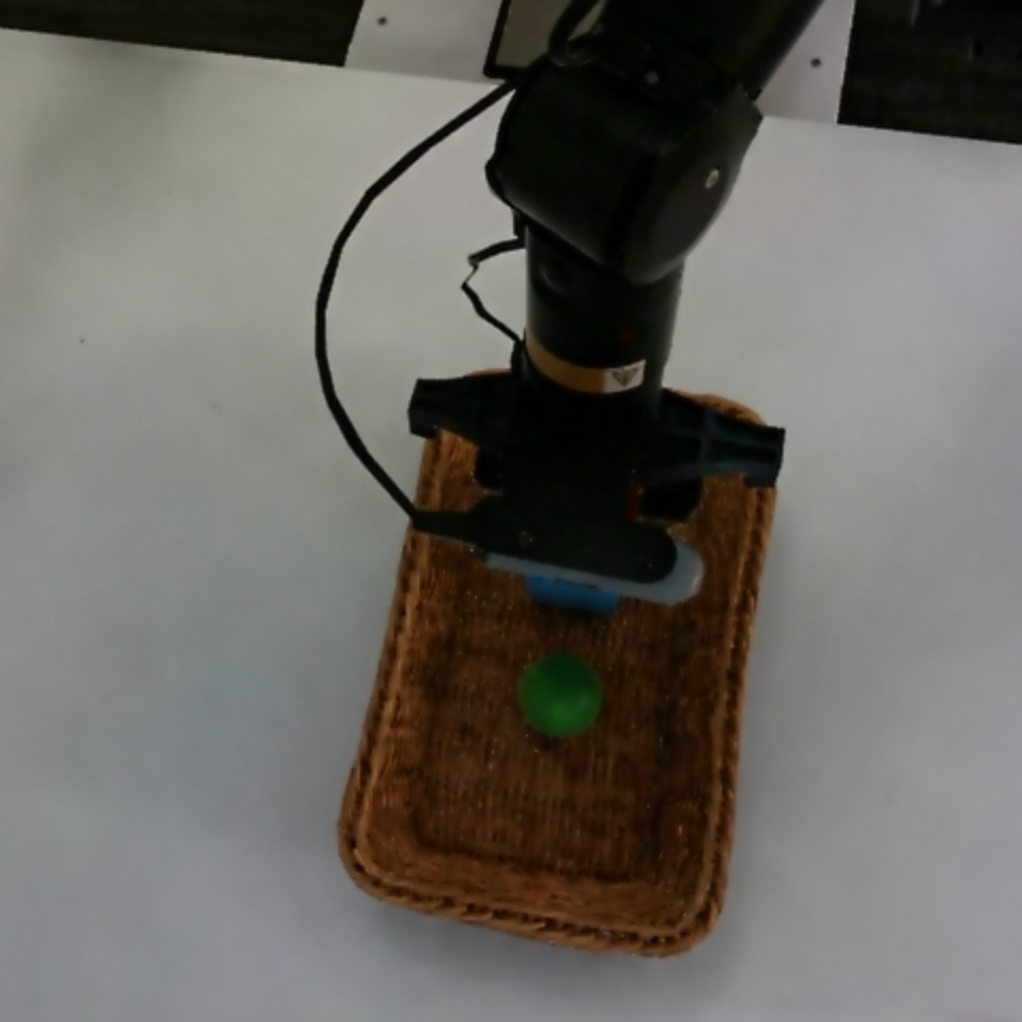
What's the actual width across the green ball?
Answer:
The width of the green ball is 4.3 centimetres.
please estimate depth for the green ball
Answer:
As far as I can tell, the green ball is 56.0 centimetres from the camera.
